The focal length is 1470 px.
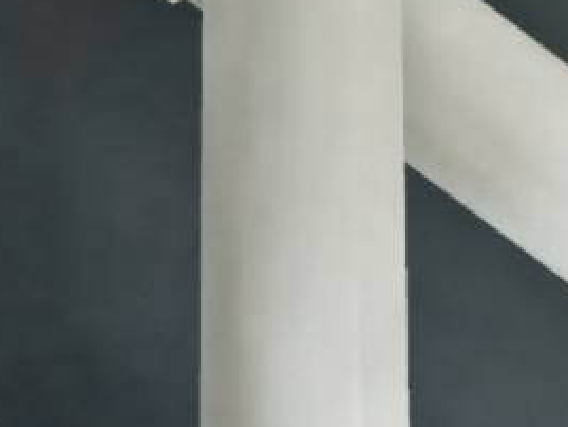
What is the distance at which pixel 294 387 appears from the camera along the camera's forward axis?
0.177 meters

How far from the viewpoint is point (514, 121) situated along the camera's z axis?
215mm

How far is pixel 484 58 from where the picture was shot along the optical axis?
0.216 m

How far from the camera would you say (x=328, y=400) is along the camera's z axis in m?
0.177

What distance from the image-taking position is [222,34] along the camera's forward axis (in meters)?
0.189

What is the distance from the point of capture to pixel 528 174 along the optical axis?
8.54 inches

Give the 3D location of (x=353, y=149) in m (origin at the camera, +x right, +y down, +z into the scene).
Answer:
(0.009, -0.008, 0.183)

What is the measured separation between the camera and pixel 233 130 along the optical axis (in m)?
0.185

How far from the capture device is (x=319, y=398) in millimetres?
177

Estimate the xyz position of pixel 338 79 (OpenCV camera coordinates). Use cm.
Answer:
(0.7, -1.7, 18.4)

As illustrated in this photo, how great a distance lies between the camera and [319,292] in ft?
0.587

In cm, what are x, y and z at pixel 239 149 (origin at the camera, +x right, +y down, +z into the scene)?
(-0.6, -0.8, 18.4)
